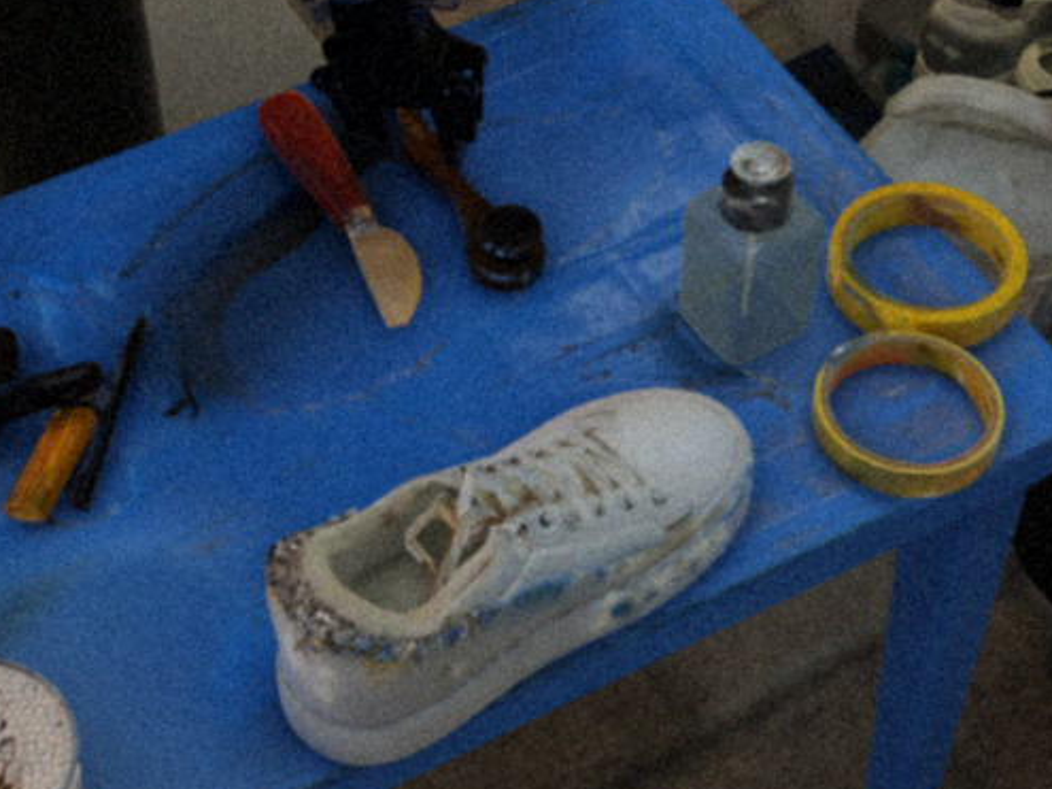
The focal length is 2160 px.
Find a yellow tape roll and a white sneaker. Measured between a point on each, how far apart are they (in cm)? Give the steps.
Yellow tape roll: pixel (972, 326), depth ≈ 111.3 cm
White sneaker: pixel (560, 545), depth ≈ 96.5 cm
Offset in the image plane ≈ 24.6 cm
Depth offset = 111.3 − 96.5 = 14.8 cm
Distance = √(offset in the image plane² + depth offset²) = √(24.6² + 14.8²) = 28.7 cm
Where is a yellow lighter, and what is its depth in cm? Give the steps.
Location: (49, 471)
Edges: (20, 520), (89, 393)
Apparent span = √((89 − 20)² + (520 − 393)²) = 145 px
Real span ≈ 7.6 cm
Depth = focal length × real span ÷ apparent span = 2160 × 7.6 ÷ 145 = 113.2 cm
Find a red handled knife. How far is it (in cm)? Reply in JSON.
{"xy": [400, 269], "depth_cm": 117.6}
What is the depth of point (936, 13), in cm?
186.9
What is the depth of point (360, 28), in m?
1.079
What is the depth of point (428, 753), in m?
1.011
